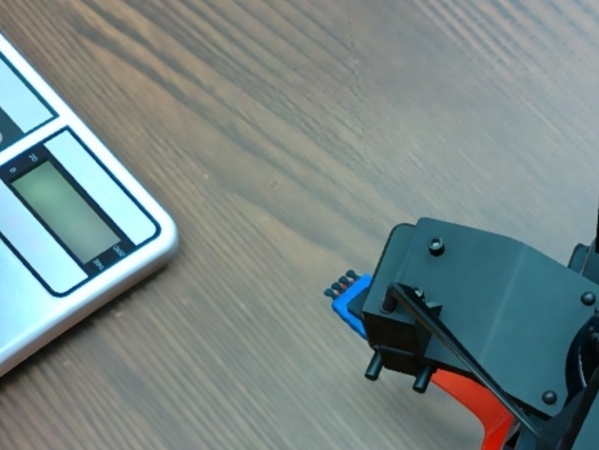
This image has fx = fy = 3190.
(1) please estimate depth for point (228, 342)
Use feet. Roughly is fine. Return JSON.
Solution: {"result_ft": 4}
(2) Checking: how far is point (142, 216) from my camera right now? Use feet. Roughly is fine. Return JSON.
Solution: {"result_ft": 4}
(3) Let me know the depth of point (359, 304). Use feet. Roughly is fine. Return JSON.
Solution: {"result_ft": 4}
